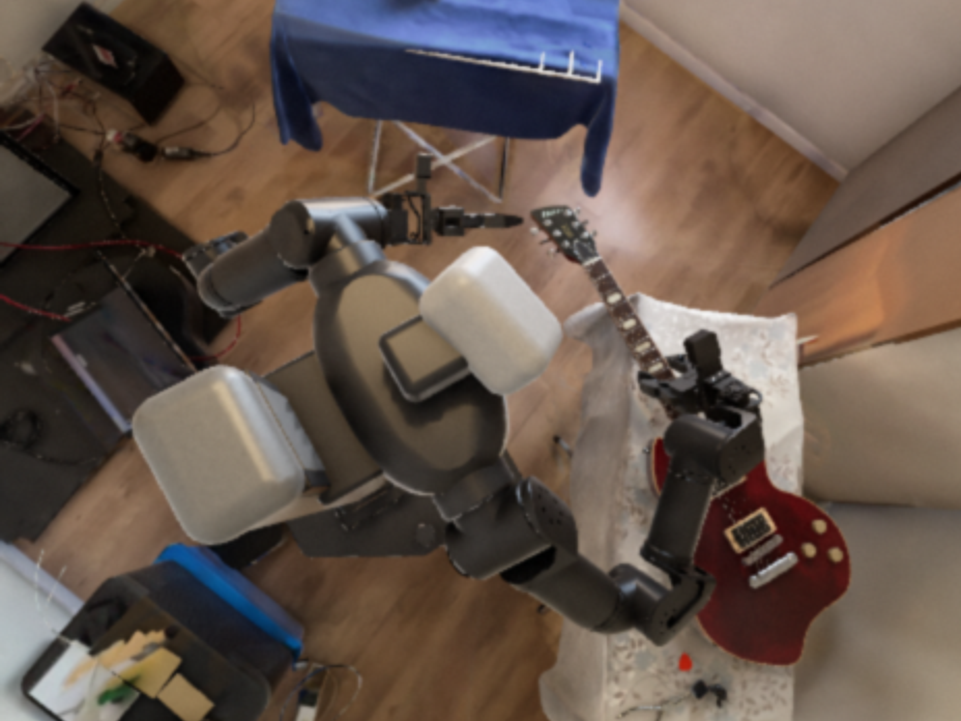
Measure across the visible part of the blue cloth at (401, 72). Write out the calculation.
Real size: about 79.8 cm
Edge pixels: (271, 67), (616, 81)
Apparent size = sqrt((616 - 271)^2 + (81 - 67)^2) = 345 px
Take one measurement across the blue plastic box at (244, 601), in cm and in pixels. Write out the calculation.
Real size: about 44.6 cm
Edge pixels: (168, 545), (304, 645)
Apparent size = sqrt((304 - 168)^2 + (645 - 545)^2) = 169 px
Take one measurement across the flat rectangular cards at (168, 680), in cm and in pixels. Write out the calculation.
Real size: about 22.5 cm
Edge pixels: (122, 648), (209, 708)
Apparent size = sqrt((209 - 122)^2 + (708 - 648)^2) = 106 px
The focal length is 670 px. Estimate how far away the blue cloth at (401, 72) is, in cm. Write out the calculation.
Depth = focal length * real size / apparent size = 670 * 79.8 / 345 = 155.0 cm
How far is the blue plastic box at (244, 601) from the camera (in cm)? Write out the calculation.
Depth = focal length * real size / apparent size = 670 * 44.6 / 169 = 176.8 cm
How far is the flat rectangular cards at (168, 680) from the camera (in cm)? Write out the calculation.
Depth = focal length * real size / apparent size = 670 * 22.5 / 106 = 142.2 cm
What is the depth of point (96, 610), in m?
1.456
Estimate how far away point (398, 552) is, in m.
1.789
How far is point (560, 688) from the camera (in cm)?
146.4
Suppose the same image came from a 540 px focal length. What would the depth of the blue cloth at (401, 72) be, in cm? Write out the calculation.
Depth = focal length * real size / apparent size = 540 * 79.8 / 345 = 124.9 cm
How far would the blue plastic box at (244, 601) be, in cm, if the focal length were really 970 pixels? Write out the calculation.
Depth = focal length * real size / apparent size = 970 * 44.6 / 169 = 256.0 cm
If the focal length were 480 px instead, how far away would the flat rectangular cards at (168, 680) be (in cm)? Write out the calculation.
Depth = focal length * real size / apparent size = 480 * 22.5 / 106 = 101.9 cm
